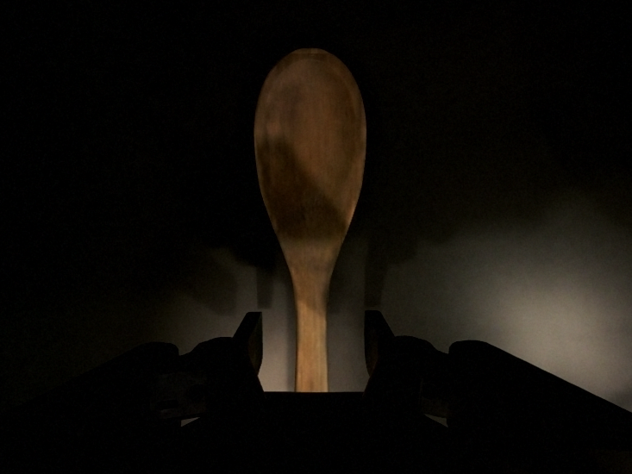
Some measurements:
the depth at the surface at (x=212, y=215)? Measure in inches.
around 7.3 inches

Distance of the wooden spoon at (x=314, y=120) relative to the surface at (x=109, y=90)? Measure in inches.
around 3.5 inches

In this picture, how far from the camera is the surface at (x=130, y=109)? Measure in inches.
around 6.9 inches

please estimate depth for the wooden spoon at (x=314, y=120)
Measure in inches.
around 6.8 inches

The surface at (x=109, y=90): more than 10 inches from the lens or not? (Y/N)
N

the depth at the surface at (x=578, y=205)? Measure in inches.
around 7.4 inches

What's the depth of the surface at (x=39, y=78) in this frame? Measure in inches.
around 6.8 inches

